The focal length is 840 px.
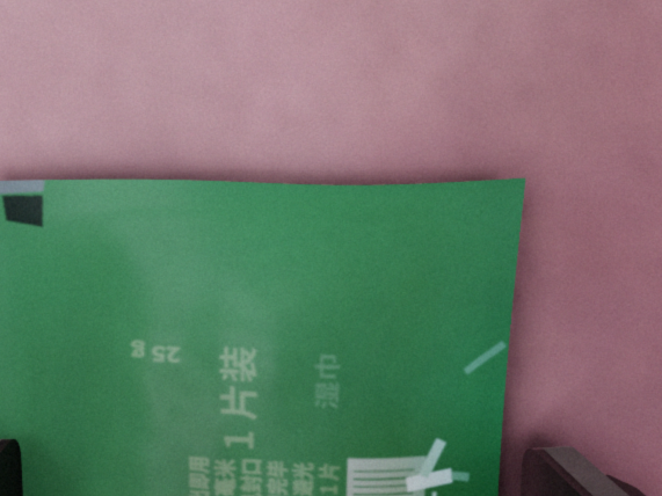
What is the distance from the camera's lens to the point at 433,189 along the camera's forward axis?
0.427 feet

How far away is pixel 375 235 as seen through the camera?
0.131 metres

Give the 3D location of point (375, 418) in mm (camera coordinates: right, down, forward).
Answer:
(7, 27, 132)

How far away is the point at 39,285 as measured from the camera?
0.443 feet

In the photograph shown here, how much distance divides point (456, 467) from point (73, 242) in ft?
0.233

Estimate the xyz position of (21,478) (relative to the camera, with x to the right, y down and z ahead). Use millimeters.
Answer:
(-52, 39, 141)

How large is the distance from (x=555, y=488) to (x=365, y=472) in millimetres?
29

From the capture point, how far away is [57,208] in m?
0.132

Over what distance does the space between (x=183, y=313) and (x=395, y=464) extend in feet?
0.134

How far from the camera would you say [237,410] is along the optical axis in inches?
5.24

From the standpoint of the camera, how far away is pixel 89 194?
0.132 meters

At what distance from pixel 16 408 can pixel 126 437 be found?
0.020 m

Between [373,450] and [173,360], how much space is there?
34 millimetres

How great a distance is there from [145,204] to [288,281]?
1.00 inches

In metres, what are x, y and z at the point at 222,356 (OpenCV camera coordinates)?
(-0.017, 0.017, 0.132)

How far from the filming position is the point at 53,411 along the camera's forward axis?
0.454 feet

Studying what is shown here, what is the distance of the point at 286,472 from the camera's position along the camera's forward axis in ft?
0.441

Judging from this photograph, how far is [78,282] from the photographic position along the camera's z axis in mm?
134
